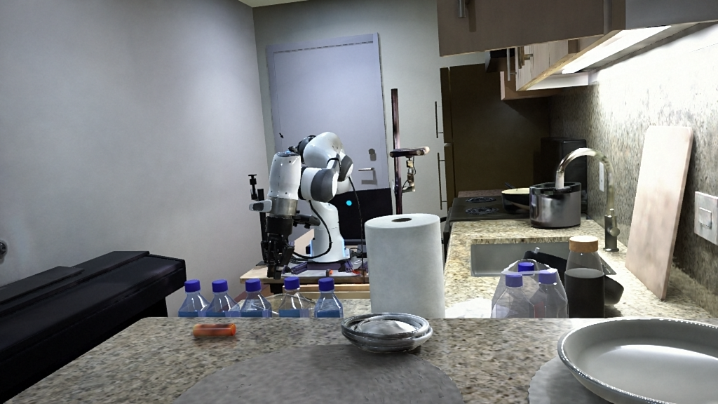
Which one is more in the foreground, the white paper towel roll at (393, 261) or the cutting board at (648, 229)? the white paper towel roll
How much distance separates the camera from point (79, 52)? 258 cm
does the camera sit more than 140 cm from point (90, 279) yes
At what distance from the camera does point (287, 392) appear? 72 cm
